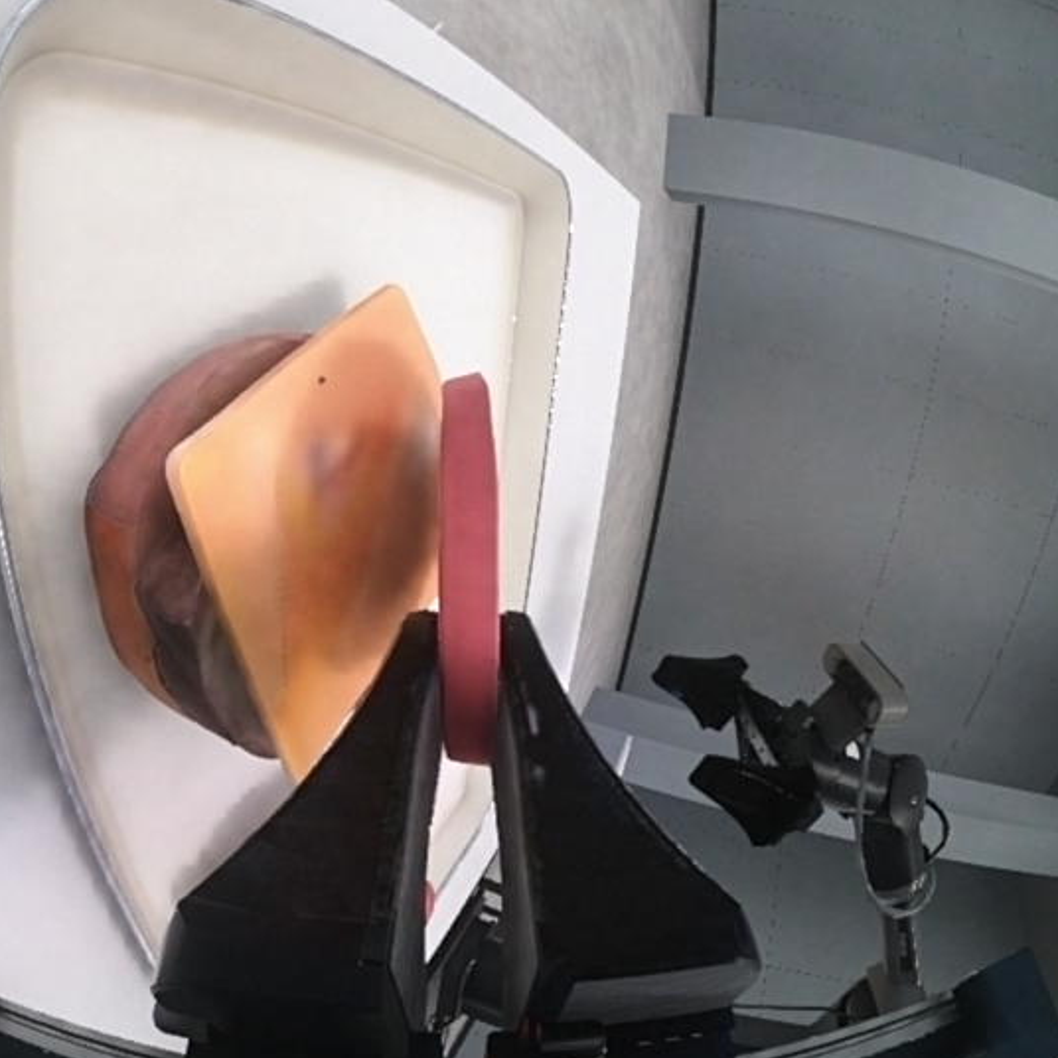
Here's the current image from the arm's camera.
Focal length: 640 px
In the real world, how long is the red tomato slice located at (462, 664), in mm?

66 millimeters.

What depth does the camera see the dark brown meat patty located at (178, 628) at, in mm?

99 millimeters.

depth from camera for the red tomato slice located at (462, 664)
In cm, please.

9.1 centimeters.

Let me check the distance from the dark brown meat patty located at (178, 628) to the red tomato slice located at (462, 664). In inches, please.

1.9 inches.

